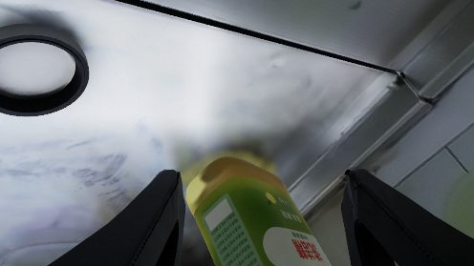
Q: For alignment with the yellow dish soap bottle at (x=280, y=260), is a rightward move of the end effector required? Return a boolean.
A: True
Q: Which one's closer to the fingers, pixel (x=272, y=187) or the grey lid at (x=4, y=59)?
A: grey lid at (x=4, y=59)
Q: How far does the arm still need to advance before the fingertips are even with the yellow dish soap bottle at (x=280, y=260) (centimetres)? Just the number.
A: 14.8
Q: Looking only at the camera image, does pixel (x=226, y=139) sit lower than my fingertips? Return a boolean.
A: False
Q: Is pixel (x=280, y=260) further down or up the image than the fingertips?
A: Down
